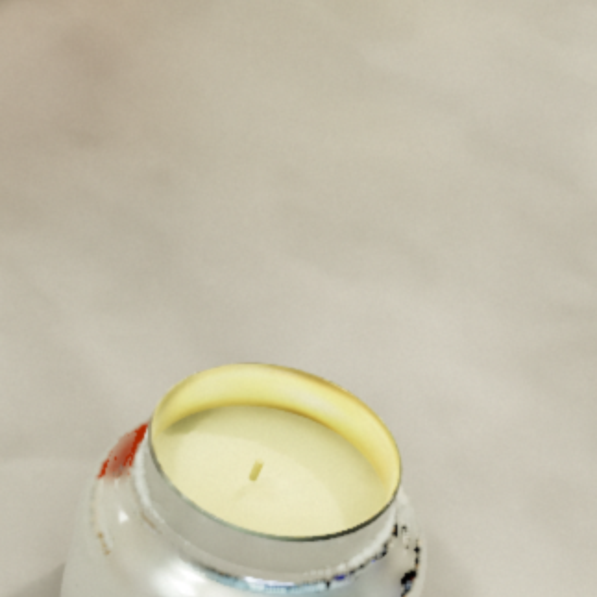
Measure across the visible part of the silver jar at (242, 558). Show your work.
Real size ≈ 8.0 cm
Opposite edges: (74, 523), (419, 596)
Apparent size = √((419 - 74)² + (596 - 523)²) = 353 px
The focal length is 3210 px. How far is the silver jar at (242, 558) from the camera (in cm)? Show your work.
Depth = focal length × real size / apparent size = 3210 × 8.0 / 353 = 72.7 cm
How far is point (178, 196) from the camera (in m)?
0.883
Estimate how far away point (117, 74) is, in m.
0.919
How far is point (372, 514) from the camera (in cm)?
73.5
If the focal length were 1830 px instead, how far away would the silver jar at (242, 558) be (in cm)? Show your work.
Depth = focal length × real size / apparent size = 1830 × 8.0 / 353 = 41.5 cm
